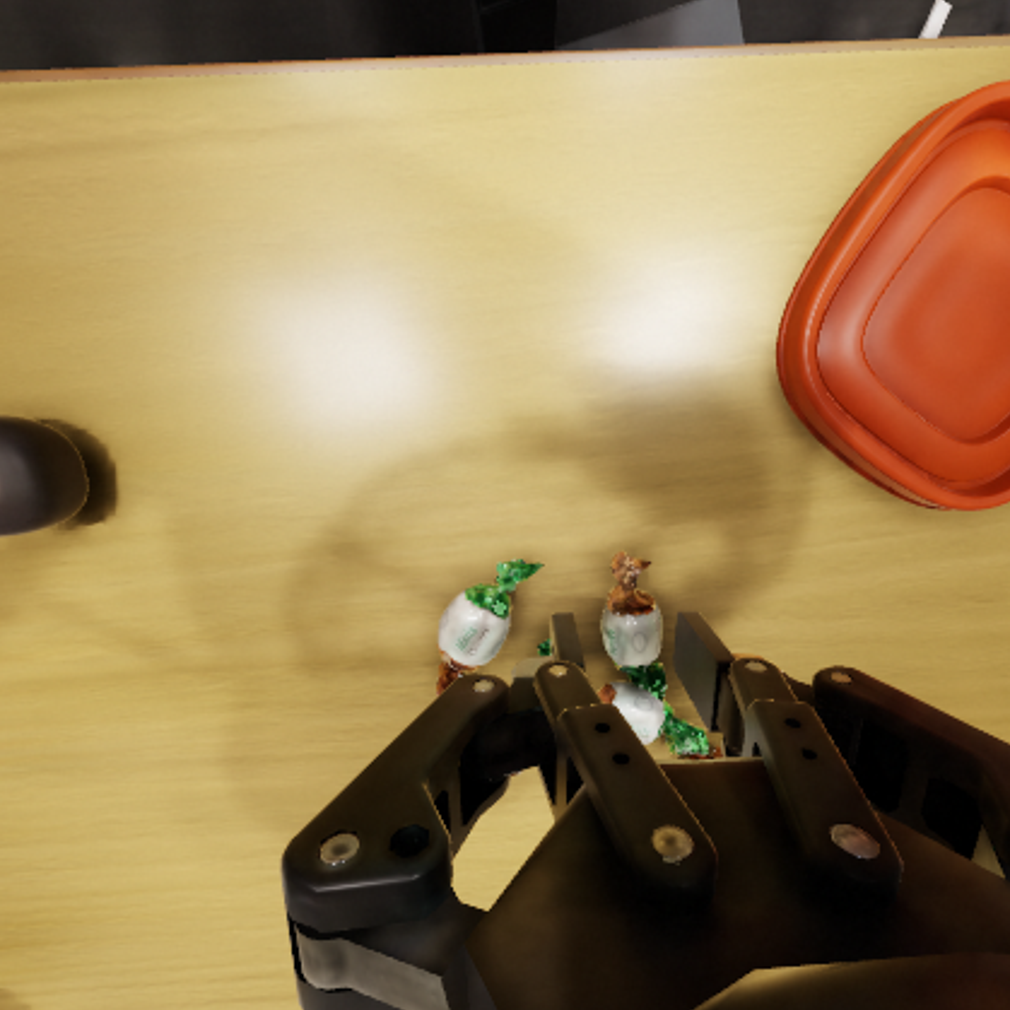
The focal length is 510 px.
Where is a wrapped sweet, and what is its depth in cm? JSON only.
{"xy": [625, 632], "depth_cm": 17.7}
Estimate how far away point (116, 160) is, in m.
0.147
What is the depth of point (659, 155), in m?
0.154
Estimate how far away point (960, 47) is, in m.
0.152
